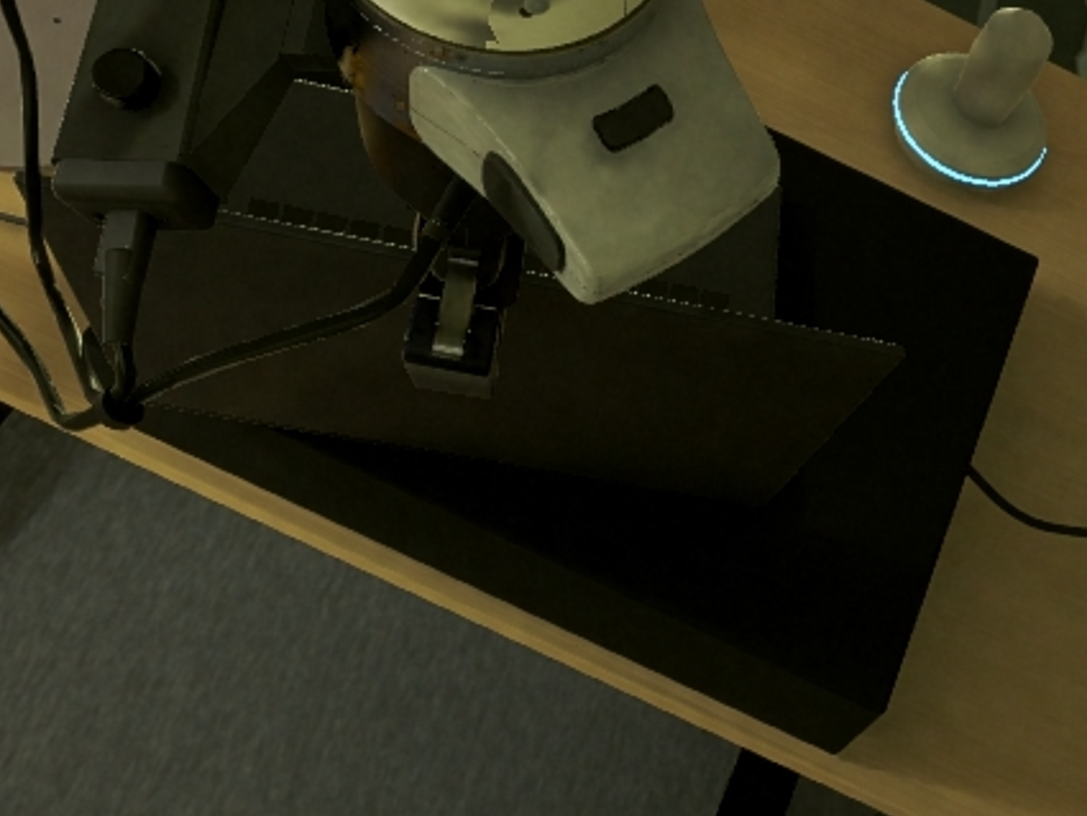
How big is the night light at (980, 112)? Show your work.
Real span ≈ 10.9 cm
Edges: (910, 158), (1038, 76)
Span in pixels = √((1038 - 910)² + (158 - 76)²) = 152 px
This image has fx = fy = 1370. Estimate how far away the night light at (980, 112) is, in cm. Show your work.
Distance from the camera = focal length · real span / span in pixels = 1370 · 10.9 / 152 = 98.2 cm
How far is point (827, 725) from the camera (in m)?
0.790
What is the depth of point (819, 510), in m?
0.796
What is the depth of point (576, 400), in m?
0.640
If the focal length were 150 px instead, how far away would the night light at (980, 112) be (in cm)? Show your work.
Distance from the camera = focal length · real span / span in pixels = 150 · 10.9 / 152 = 10.8 cm
